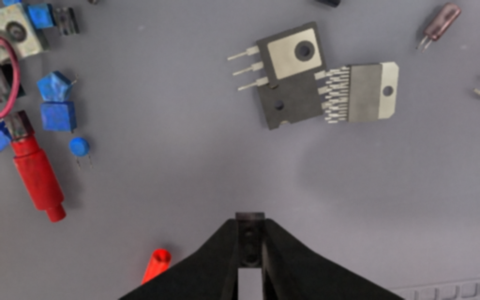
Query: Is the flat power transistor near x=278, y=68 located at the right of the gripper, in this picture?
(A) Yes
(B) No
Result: A
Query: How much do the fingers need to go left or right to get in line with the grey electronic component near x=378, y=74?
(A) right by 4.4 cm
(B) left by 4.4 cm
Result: A
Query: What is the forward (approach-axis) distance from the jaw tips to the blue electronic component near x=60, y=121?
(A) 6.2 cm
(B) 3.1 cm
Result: B
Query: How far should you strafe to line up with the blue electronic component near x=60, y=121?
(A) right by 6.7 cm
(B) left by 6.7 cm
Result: B
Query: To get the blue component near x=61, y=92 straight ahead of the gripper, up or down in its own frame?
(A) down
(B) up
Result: B
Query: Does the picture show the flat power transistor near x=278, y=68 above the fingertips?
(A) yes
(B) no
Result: A
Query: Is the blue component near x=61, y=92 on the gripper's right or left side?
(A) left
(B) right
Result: A
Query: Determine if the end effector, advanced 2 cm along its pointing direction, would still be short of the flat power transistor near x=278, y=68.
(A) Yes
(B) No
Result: A
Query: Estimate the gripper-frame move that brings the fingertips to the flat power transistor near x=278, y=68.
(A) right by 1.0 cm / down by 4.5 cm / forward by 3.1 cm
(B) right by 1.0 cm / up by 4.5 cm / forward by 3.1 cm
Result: B
